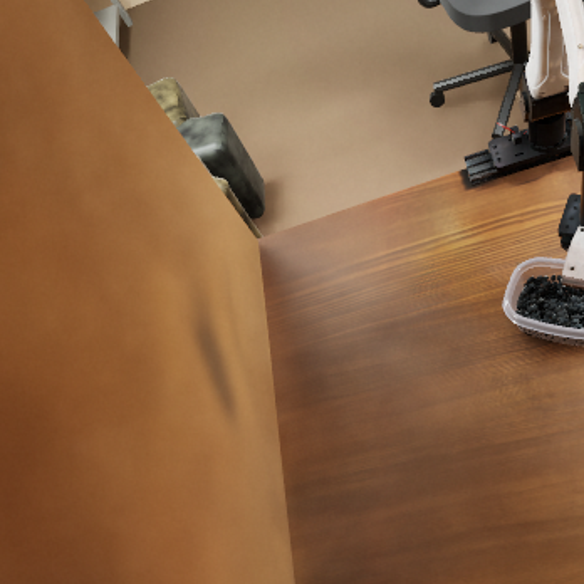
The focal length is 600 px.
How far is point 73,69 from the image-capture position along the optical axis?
30.11 inches

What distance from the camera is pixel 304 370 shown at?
1.01m

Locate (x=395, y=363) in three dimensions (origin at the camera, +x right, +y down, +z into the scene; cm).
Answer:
(17.1, 11.9, 95.4)

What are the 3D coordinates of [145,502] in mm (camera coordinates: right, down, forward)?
(-136, 203, 577)

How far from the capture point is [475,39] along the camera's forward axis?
2.45 metres

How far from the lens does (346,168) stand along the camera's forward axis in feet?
7.64

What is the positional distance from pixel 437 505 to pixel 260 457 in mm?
265

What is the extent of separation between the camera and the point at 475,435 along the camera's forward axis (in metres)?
0.83

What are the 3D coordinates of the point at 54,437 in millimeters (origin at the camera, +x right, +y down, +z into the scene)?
(-184, 120, 503)

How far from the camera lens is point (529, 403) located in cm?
82.8

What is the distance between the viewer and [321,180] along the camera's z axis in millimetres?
2343

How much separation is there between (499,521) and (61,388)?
568 mm

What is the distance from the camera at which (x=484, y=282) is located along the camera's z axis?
972 millimetres

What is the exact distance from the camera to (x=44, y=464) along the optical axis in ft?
1.58

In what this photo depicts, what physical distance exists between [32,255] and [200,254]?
1.201ft
